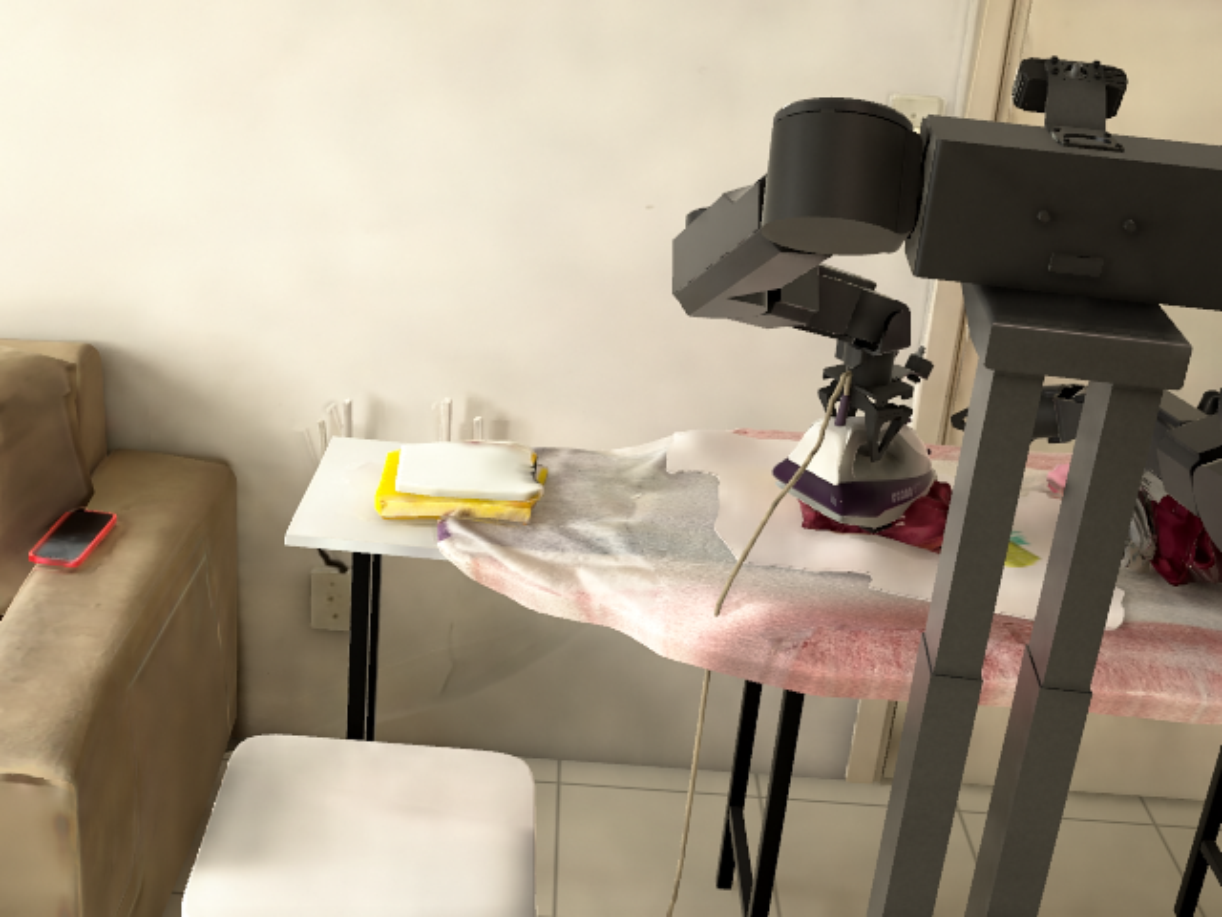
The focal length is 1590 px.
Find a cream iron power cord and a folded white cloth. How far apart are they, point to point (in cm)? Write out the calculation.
Cream iron power cord: at (821, 434), depth ≈ 191.3 cm
Folded white cloth: at (443, 469), depth ≈ 203.2 cm
Gap across the image ≈ 46.9 cm
Depth gap = 203.2 − 191.3 = 11.9 cm
Total distance = √(gap across the image² + depth gap²) = √(46.9² + 11.9²) = 48.4 cm
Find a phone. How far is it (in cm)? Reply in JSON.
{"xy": [86, 535], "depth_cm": 224.8}
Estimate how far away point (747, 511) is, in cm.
207.4
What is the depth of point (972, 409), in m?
1.333
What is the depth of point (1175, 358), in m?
1.238
